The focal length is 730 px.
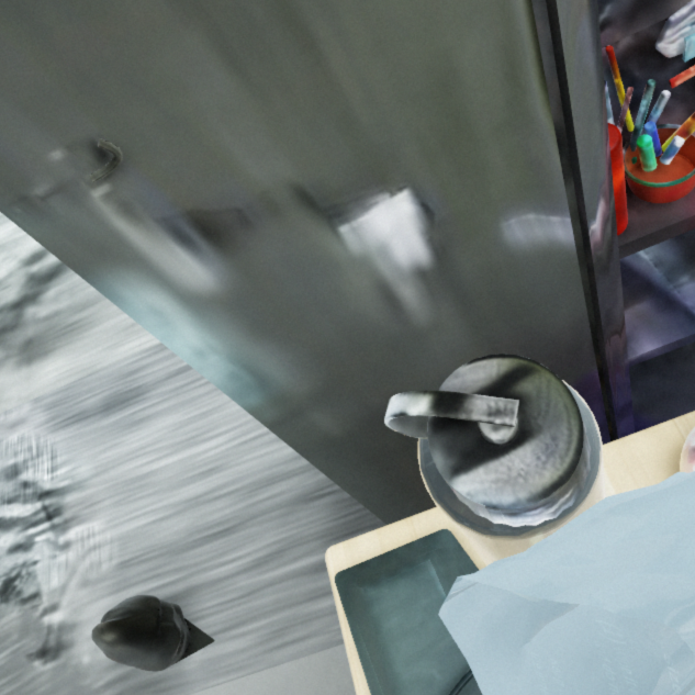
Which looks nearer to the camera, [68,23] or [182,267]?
[68,23]

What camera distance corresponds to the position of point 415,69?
553 millimetres

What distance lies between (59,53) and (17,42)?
26mm

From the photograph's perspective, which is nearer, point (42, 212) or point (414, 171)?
point (42, 212)

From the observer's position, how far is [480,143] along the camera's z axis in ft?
2.067

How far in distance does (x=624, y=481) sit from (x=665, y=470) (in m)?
0.026

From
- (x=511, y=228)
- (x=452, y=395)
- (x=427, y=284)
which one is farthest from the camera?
(x=427, y=284)

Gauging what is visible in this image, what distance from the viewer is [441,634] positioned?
42.8 centimetres

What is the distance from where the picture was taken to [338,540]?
157.8cm

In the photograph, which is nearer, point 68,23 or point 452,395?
point 452,395

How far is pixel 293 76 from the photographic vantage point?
535mm

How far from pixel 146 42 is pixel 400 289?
37.7 cm

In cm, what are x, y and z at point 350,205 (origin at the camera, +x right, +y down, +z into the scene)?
(0.3, -12.9, 65.9)

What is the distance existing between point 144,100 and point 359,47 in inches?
6.32

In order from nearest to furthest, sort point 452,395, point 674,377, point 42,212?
point 452,395
point 42,212
point 674,377

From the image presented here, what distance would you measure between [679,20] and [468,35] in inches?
14.01

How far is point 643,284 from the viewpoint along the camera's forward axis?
107.8cm

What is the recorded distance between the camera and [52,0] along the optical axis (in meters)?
0.453

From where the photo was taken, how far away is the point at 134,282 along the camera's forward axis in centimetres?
68.1

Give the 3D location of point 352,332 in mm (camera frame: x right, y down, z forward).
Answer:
(6, -18, 827)

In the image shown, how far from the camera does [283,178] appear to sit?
615 millimetres

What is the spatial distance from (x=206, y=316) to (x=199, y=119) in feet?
0.805

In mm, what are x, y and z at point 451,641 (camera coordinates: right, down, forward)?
(60, 170, 424)
